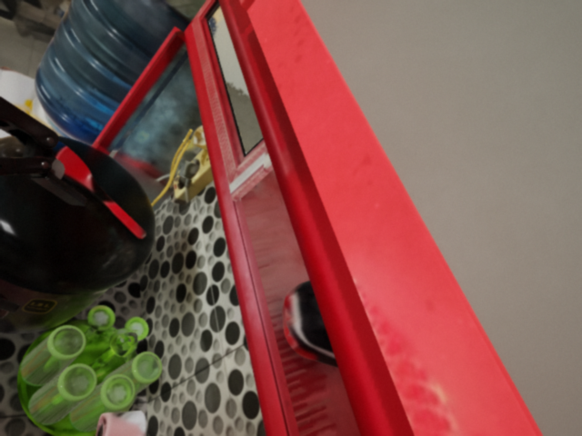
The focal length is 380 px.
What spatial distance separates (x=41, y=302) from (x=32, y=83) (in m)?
0.563

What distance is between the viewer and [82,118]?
2.405 ft

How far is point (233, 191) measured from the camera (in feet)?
1.270

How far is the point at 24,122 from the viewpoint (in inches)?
10.44

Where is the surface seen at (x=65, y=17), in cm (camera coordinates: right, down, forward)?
(-40.9, -36.3, 68.5)

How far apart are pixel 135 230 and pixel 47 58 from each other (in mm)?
396

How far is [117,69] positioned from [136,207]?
249 mm

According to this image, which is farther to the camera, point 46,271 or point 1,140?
point 1,140

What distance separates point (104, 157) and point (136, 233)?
0.173 m

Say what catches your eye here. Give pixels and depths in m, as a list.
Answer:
- upturned clear glasses (33,365): 0.575 m

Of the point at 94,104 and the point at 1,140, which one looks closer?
the point at 1,140

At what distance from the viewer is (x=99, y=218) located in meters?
0.588

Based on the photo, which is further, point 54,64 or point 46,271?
point 54,64

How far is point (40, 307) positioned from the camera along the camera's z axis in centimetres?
55.9

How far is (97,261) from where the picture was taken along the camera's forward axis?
56.1 centimetres

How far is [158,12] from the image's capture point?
2.019 feet

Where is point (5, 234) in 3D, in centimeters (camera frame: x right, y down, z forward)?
(-37.3, 2.2, 49.5)

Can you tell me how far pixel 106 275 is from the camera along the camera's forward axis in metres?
0.574
